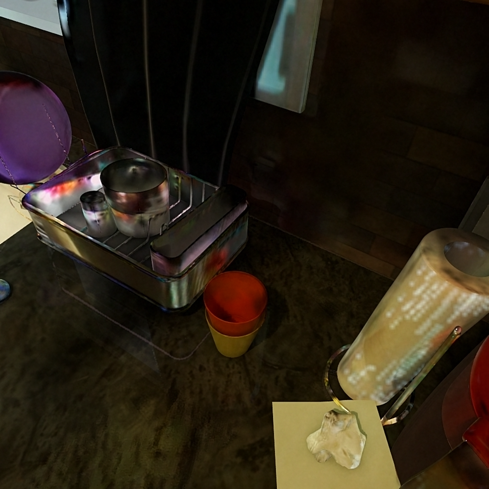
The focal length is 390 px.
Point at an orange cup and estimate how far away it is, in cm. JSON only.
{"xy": [231, 291], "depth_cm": 56.9}
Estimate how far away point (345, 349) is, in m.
0.60
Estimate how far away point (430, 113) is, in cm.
51.2
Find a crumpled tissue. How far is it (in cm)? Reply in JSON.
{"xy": [328, 442], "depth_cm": 48.0}
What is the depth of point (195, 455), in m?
0.49
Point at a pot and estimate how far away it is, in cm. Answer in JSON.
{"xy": [129, 203], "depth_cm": 62.9}
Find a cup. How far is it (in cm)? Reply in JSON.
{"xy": [90, 206], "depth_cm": 63.8}
